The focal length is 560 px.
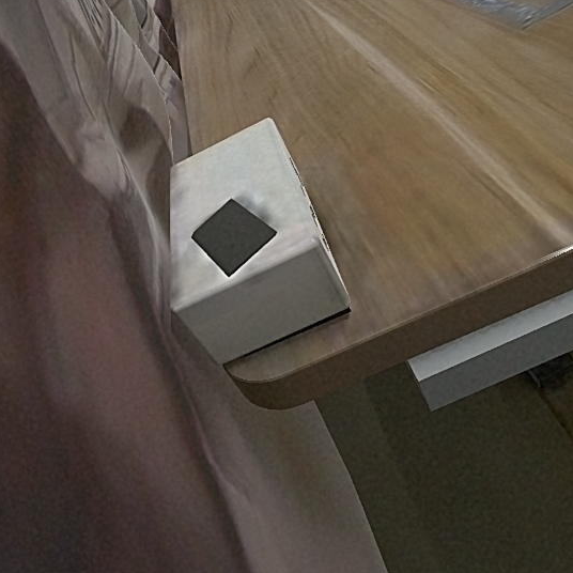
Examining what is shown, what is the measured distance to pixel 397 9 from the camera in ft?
1.681

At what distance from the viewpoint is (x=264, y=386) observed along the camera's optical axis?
0.256 m

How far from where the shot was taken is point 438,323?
248mm

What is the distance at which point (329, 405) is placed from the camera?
1317mm

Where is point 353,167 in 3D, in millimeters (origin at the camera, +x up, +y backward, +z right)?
(75, -350, 42)

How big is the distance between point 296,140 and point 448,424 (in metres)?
0.916

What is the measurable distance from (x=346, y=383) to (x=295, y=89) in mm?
303

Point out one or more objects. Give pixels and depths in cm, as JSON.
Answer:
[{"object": "white box", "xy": [249, 201], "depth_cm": 27.6}]

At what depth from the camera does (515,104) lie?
0.328 meters

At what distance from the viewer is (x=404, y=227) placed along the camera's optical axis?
289 mm

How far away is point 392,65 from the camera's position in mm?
431

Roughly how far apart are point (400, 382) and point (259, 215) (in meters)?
1.088

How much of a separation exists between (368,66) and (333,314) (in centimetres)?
27.1

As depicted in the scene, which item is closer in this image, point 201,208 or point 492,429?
point 201,208

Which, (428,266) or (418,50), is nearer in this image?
(428,266)

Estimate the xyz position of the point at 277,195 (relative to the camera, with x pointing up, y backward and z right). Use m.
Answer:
(0.044, -0.269, -0.004)

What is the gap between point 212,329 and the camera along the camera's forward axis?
9.88 inches

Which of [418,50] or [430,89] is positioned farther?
[418,50]
